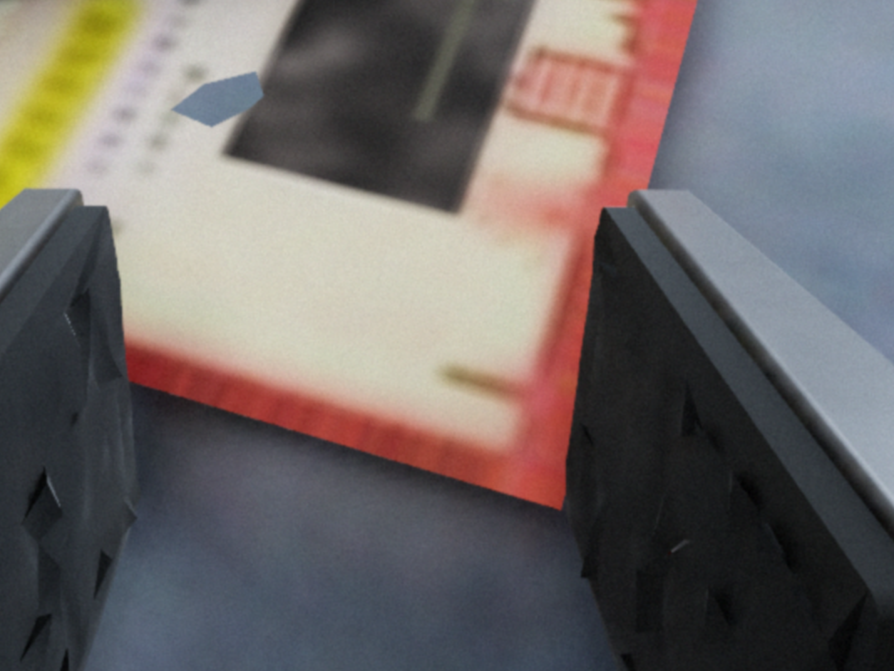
Follow the gripper's pointing line: does it get within 0.047 m of the point at <32, 101>?
a. No b. Yes
b.
What distance lies between the point at <722, 153> and the tips of the gripper?
a. 0.06 m b. 0.19 m c. 0.09 m d. 0.13 m
a.
Give the straight-line distance between the point at <223, 34> and the tool tip.
a. 0.03 m b. 0.11 m c. 0.06 m
c.
